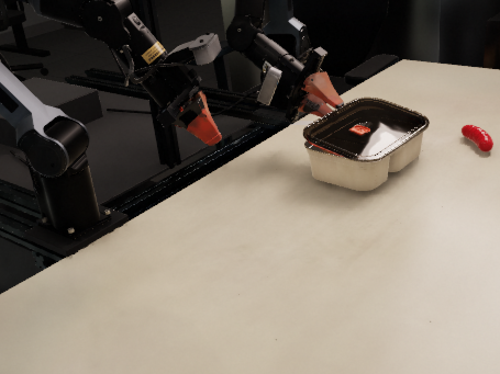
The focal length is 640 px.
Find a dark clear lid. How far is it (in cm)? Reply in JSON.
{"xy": [331, 133], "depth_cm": 109.7}
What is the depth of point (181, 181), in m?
1.259
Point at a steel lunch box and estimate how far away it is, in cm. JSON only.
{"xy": [330, 170], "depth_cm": 108.9}
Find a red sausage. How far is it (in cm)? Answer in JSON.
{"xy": [480, 135], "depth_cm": 117.3}
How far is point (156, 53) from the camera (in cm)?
87.6
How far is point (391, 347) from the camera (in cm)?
73.6
